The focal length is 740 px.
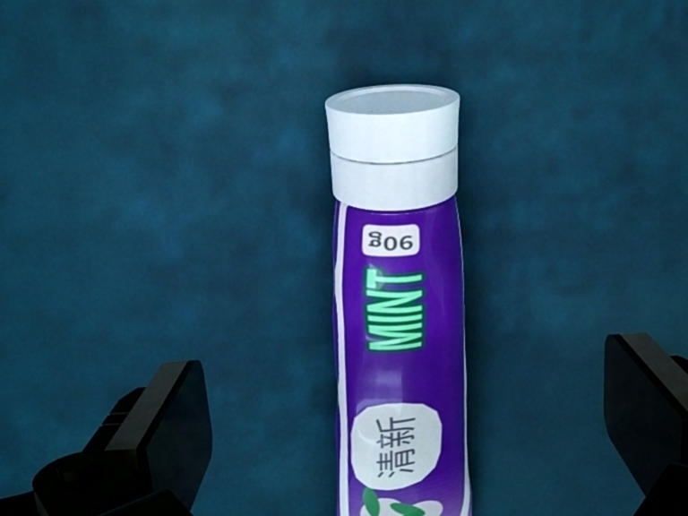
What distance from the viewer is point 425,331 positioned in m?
0.20

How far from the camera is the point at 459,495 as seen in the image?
23.7 cm

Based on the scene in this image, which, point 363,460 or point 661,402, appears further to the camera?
point 363,460

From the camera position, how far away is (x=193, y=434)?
0.14 meters

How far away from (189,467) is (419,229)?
0.263 ft

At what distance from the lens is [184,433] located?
135 mm

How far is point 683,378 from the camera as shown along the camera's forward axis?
0.398 ft

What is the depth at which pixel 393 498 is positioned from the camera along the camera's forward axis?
226mm

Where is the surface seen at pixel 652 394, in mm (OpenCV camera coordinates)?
(50, 22, 121)

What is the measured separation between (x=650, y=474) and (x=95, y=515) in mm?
88

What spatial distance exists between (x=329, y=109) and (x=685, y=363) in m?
0.10

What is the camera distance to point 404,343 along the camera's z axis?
0.20 m

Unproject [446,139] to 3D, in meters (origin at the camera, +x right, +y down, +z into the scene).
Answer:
(0.025, -0.028, 0.177)

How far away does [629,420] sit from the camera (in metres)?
0.13

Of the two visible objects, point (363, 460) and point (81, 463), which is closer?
point (81, 463)

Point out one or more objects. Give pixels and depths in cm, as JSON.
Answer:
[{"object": "toothpaste tube", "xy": [378, 175], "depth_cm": 17.6}]

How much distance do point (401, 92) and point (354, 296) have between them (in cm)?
5.5

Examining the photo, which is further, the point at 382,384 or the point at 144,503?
the point at 382,384
